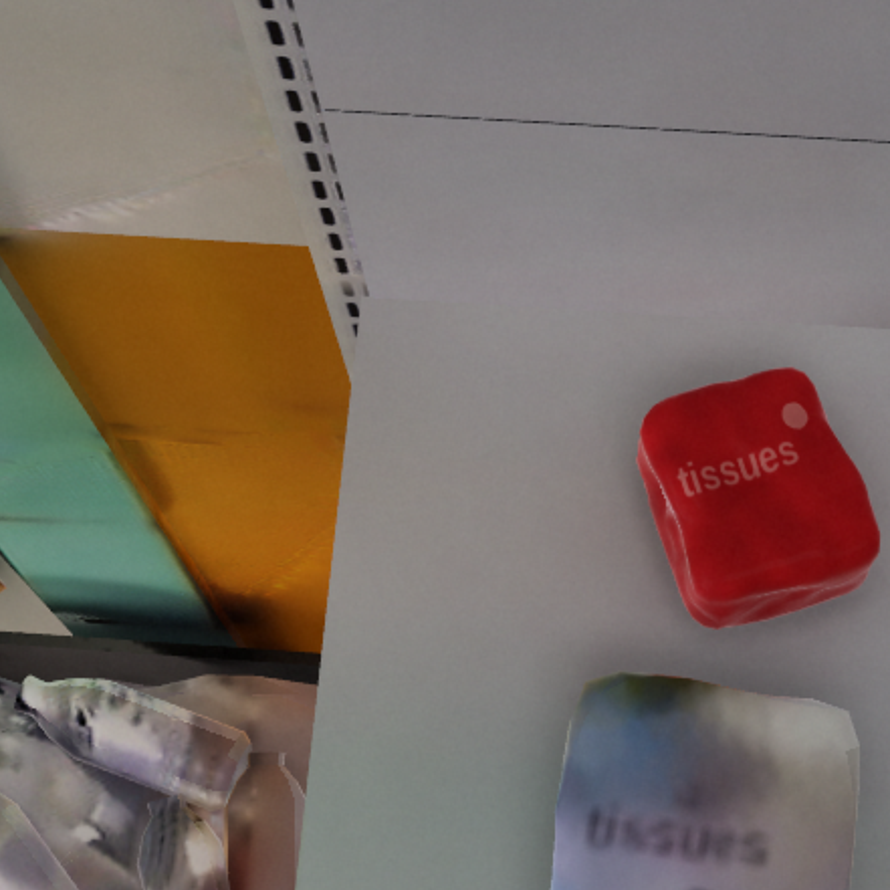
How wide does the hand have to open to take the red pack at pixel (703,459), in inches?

3.1 in

